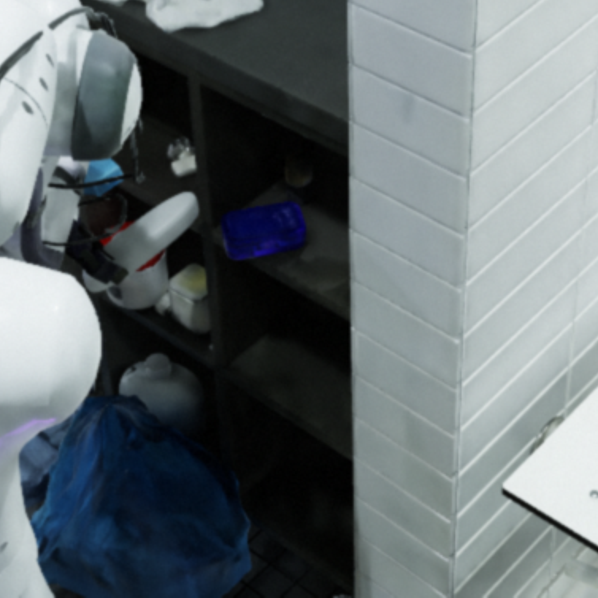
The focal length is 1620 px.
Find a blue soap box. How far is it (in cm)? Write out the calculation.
Position in the image: (251, 221)
Endpoints: (222, 235), (304, 220)
Size in pixels = √((304 − 222)² + (235 − 220)²) = 83 px
Physical size ≈ 10.4 cm
Depth = focal length × physical size ÷ size in pixels = 1620 × 10.4 ÷ 83 = 203.0 cm
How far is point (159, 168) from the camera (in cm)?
217.4
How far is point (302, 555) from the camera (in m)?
2.315
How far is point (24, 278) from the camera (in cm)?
100.2
